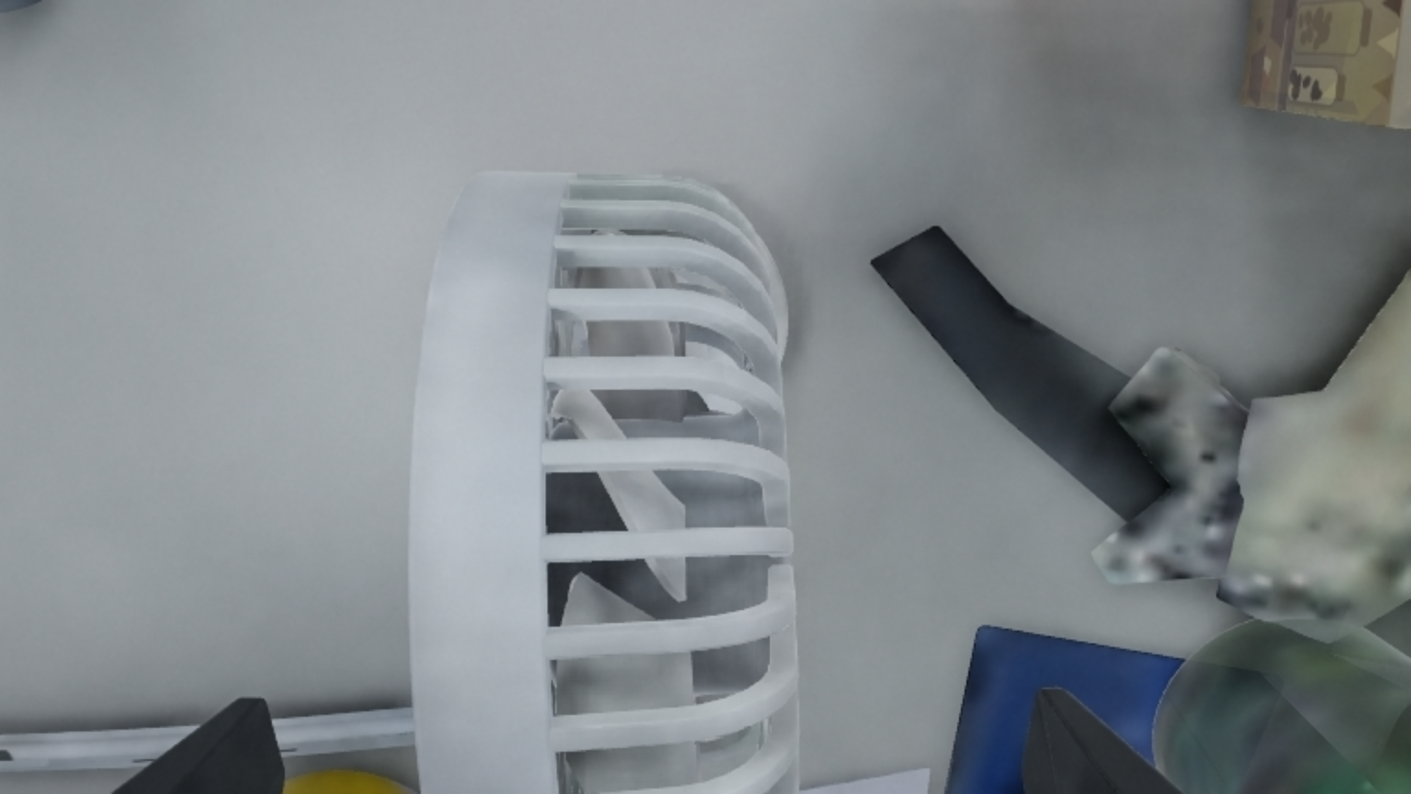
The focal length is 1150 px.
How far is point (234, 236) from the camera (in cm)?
31.0
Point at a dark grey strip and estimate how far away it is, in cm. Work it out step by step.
Position in the image: (1103, 460)
Edges: (992, 407), (1056, 332)
Size in the image = √((1056 − 992)² + (407 − 332)²) = 99 px
Physical size ≈ 2.7 cm
Distance = focal length × physical size ÷ size in the image = 1150 × 2.7 ÷ 99 = 31.4 cm
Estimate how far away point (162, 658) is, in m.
0.34
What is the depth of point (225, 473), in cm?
32.8
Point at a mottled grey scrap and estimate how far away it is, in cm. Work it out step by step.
Position in the image: (1184, 397)
Edges: (1161, 580), (1187, 356)
Size in the image = √((1187 − 1161)² + (580 − 356)²) = 226 px
Physical size ≈ 6.6 cm
Distance = focal length × physical size ÷ size in the image = 1150 × 6.6 ÷ 226 = 33.6 cm
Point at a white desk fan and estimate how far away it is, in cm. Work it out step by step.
Position in the image: (656, 379)
Edges: (410, 482), (789, 482)
Size in the image = 789 − 410 = 379 px
Physical size ≈ 3.8 cm
Distance = focal length × physical size ÷ size in the image = 1150 × 3.8 ÷ 379 = 11.5 cm
